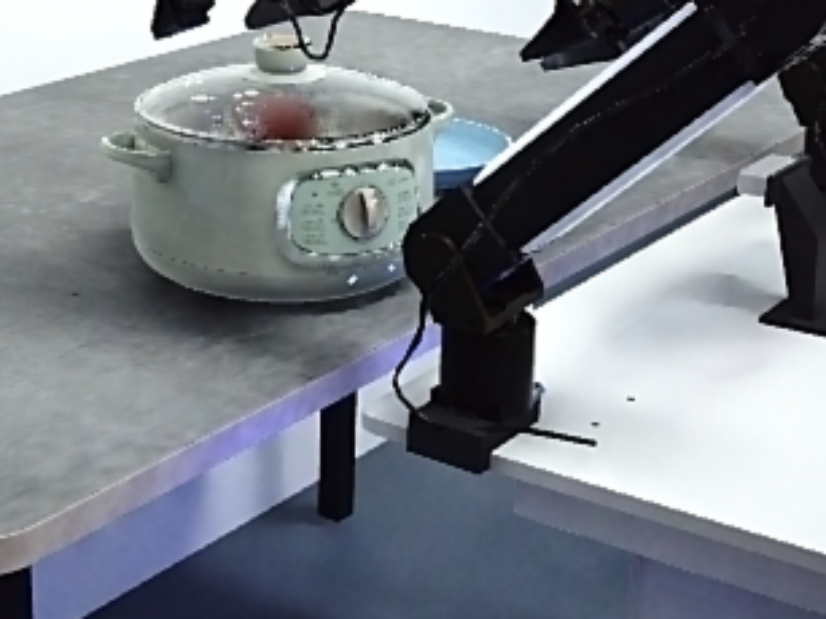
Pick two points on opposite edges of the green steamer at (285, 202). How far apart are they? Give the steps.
Actual span ≈ 23.8 cm
Edge pixels: (131, 208), (433, 197)
Span in pixels = √((433 - 131)² + (208 - 197)²) = 302 px
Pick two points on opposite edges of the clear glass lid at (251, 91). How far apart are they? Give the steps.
Actual span ≈ 22.4 cm
Edge pixels: (142, 91), (419, 91)
Span in pixels = 419 - 142 = 277 px
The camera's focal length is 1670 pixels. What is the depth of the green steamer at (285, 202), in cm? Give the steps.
Distance from the camera = focal length × actual span / span in pixels = 1670 × 23.8 / 302 = 131.6 cm
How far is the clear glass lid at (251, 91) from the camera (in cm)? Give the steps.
Distance from the camera = focal length × actual span / span in pixels = 1670 × 22.4 / 277 = 135.0 cm
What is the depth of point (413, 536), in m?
2.483
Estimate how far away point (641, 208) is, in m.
1.531
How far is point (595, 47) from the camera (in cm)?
165.2
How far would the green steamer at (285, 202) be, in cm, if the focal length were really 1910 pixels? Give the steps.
Distance from the camera = focal length × actual span / span in pixels = 1910 × 23.8 / 302 = 150.5 cm
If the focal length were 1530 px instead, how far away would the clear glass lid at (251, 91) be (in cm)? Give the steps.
Distance from the camera = focal length × actual span / span in pixels = 1530 × 22.4 / 277 = 123.7 cm
